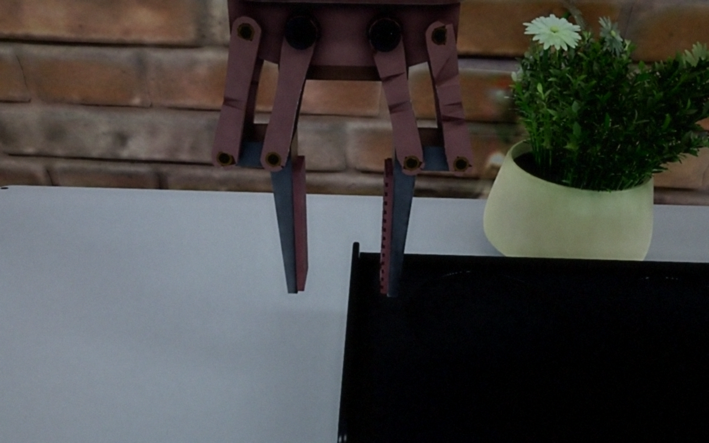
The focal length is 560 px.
> Is it more than 20cm from the camera to the artificial plant @ 544,205?
A) Yes
B) No
A) Yes
> how far is it pixel 181,76 to the artificial plant @ 544,205
A) 104cm
B) 21cm
C) 61cm
D) 35cm
D) 35cm
> Find out if pixel 302,41 is farther than 30cm from the camera
A) Yes
B) No
B) No
> i need the depth for pixel 401,410
A) 23cm
B) 3cm
C) 12cm
D) 6cm
A) 23cm
